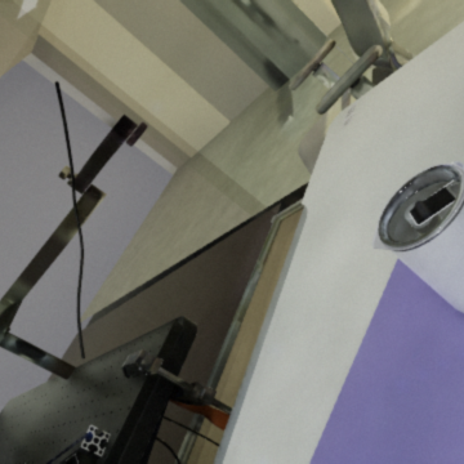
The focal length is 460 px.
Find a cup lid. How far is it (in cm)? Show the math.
Location: (411, 219)
Edge pixels: (380, 248), (461, 167)
Apparent size = sqrt((461 - 380)^2 + (248 - 167)^2) = 115 px
True size ≈ 8.8 cm
Distance from the camera = focal length * true size / apparent size = 460 * 8.8 / 115 = 35.2 cm
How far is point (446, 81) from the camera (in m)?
0.707
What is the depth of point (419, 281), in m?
0.470
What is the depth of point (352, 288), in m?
0.559
